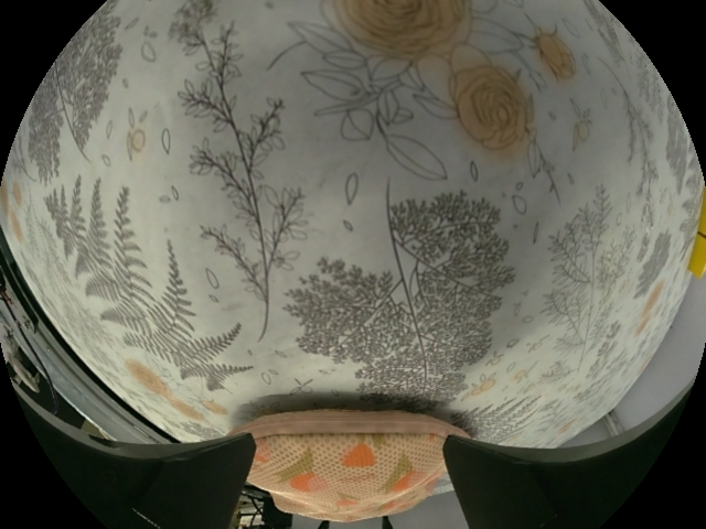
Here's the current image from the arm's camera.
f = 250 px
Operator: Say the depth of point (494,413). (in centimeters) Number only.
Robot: 14.7
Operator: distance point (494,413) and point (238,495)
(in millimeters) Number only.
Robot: 179
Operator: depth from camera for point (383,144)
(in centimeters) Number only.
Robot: 6.2
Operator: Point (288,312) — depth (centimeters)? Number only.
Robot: 8.9
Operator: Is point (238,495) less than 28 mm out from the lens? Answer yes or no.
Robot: no
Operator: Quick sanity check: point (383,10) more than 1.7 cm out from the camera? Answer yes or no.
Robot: yes
